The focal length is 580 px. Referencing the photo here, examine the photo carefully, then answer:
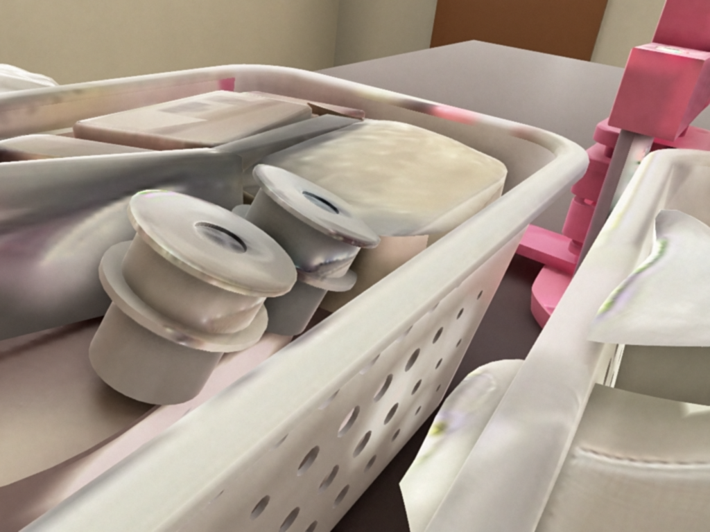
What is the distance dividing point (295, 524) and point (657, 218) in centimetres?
12.4

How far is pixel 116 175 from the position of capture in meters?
0.161

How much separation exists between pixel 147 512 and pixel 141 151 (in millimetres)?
151

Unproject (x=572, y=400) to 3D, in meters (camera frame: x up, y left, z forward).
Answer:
(-0.022, -0.036, 0.096)

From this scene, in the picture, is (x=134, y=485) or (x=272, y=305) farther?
(x=272, y=305)

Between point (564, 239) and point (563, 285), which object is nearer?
point (563, 285)

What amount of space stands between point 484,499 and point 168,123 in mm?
180

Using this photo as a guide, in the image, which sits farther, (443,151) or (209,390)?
(443,151)

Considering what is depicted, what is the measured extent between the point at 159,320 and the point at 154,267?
11 millimetres

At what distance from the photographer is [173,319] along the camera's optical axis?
12.4cm

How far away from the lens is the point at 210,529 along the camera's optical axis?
0.113m

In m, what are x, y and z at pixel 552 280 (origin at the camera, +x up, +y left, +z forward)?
(-0.009, -0.124, 0.364)

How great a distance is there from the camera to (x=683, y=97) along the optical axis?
25.0 cm

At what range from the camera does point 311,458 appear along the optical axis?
0.488ft

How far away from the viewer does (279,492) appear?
0.138m

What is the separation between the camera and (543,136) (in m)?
0.248

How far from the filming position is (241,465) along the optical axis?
0.275 ft

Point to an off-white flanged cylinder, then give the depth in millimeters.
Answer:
(213, 304), 125 millimeters
